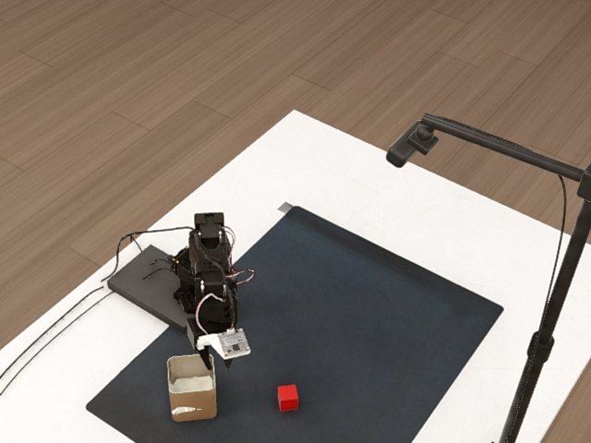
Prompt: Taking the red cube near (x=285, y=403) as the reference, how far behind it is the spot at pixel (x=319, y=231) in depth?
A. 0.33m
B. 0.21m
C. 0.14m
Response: A.

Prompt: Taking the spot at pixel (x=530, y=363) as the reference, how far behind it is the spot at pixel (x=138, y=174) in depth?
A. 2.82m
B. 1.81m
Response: B.

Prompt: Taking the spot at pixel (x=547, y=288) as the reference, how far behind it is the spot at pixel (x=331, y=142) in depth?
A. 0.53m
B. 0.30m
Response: B.

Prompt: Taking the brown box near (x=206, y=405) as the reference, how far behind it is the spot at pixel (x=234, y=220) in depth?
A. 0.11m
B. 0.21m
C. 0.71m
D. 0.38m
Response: D.

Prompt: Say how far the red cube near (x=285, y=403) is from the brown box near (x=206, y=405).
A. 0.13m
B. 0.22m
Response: A.

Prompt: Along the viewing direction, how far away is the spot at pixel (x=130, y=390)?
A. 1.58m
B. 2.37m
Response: A.

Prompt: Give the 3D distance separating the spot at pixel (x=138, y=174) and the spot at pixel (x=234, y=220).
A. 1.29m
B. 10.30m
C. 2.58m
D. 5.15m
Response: A.

